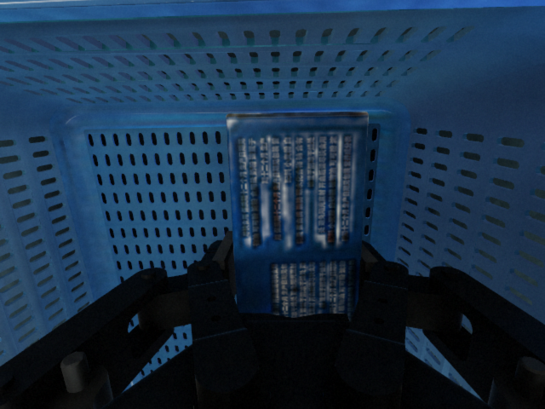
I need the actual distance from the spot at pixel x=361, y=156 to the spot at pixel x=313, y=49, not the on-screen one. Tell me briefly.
Roughly 3.8 centimetres.
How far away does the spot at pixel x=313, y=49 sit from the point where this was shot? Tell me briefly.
Around 9.4 centimetres.
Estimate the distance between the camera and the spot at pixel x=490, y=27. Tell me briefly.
The spot at pixel x=490, y=27 sits about 8.0 centimetres away.
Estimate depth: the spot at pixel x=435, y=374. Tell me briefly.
6.4 centimetres from the camera.
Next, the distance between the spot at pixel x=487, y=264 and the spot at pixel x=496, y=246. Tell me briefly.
0.9 centimetres
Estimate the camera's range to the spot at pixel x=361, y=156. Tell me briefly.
Somewhere near 10.5 centimetres.
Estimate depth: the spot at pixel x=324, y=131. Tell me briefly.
10.2 centimetres, roughly.
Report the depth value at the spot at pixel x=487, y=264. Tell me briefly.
I'd say 12.3 centimetres.
